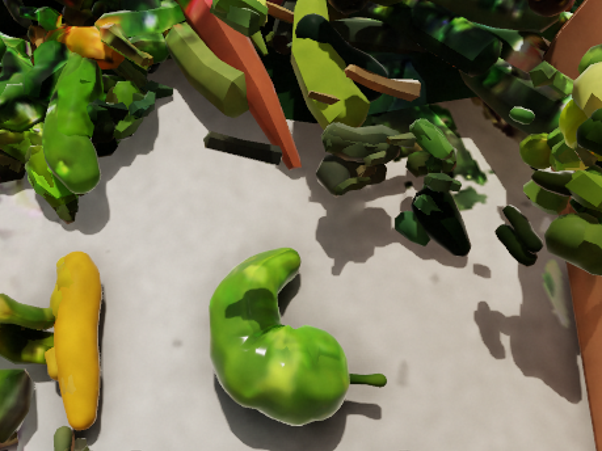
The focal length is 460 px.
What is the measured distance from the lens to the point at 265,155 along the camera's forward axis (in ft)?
0.420

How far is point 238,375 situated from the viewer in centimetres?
15.0

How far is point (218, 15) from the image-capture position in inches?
4.13

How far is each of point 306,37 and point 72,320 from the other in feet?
0.470

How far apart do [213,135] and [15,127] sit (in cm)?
11.7

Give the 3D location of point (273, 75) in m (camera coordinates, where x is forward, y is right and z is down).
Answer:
(0.229, -0.015, -0.075)

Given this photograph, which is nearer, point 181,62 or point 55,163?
point 55,163

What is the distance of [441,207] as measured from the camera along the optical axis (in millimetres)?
189

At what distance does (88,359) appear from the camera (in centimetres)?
16.3

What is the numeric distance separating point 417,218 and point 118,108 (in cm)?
13.6

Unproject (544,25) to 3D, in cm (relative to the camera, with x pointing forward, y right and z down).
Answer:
(20.6, 10.1, -8.5)

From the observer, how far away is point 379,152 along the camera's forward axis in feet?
0.571

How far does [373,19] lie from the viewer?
22.4 cm

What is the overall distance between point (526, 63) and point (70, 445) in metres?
0.252

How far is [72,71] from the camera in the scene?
193 mm
